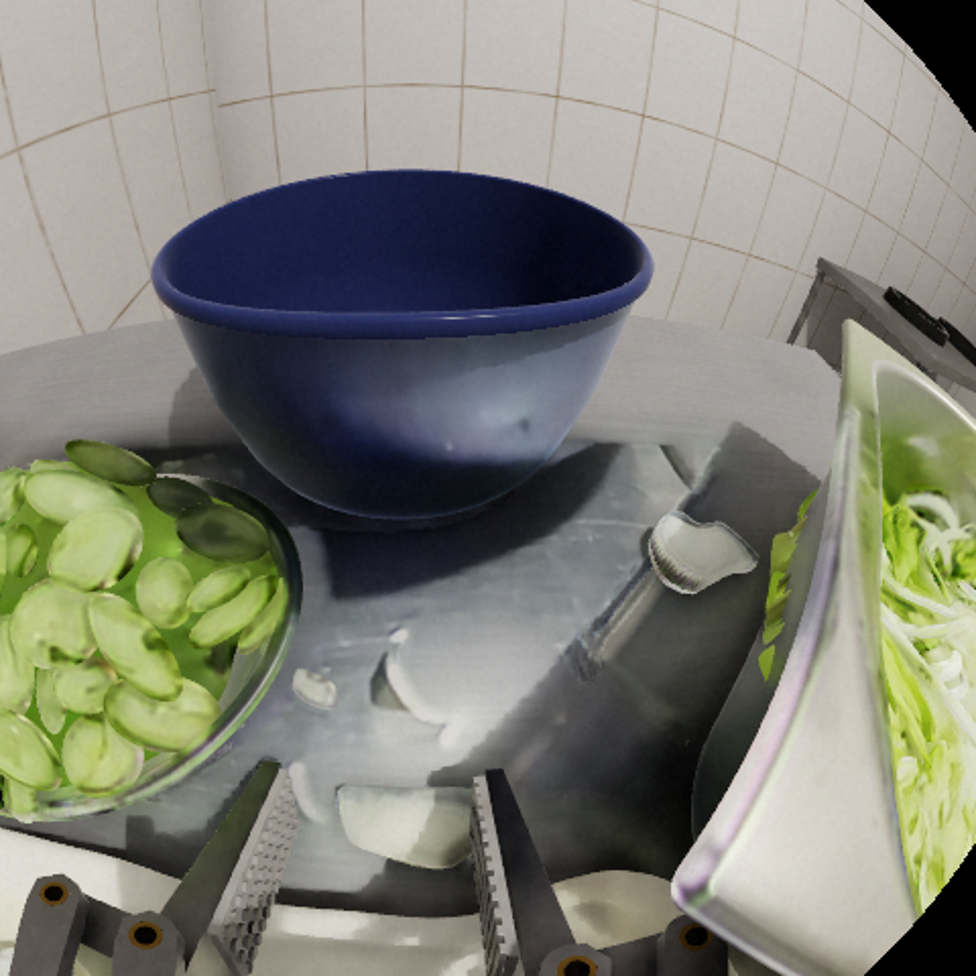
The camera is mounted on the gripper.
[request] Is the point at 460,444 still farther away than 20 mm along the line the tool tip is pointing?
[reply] yes
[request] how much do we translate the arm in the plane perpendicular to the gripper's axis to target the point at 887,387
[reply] 225 mm right, 127 mm up
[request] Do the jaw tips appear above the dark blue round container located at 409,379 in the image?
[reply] no
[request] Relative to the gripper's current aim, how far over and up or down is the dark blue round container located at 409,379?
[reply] 7 mm right, 108 mm up
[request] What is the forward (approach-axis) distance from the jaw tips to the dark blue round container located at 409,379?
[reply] 16 mm
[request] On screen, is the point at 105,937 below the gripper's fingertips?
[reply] yes
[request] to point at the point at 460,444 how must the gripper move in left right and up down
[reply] 21 mm right, 93 mm up
